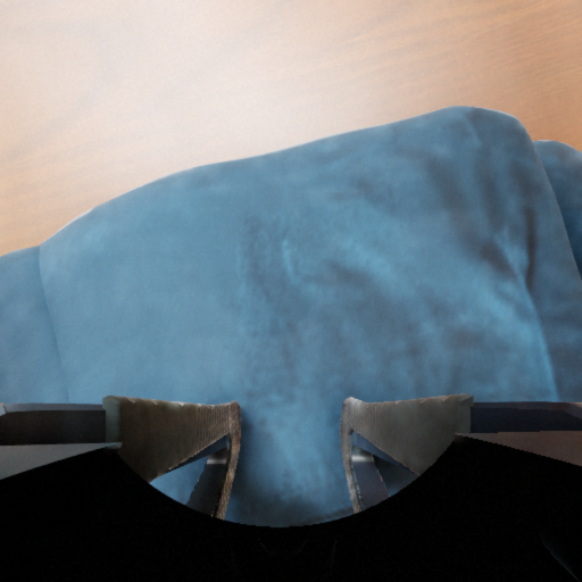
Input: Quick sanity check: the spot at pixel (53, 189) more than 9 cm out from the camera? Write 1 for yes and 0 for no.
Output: 1
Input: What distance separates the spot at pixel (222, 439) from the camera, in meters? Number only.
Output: 0.070
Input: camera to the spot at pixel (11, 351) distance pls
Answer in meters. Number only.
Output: 0.087
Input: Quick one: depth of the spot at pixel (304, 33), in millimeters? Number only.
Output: 150
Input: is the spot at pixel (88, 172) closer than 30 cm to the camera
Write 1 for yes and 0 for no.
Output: 1
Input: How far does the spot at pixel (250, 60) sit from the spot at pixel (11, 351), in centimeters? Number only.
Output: 17.0
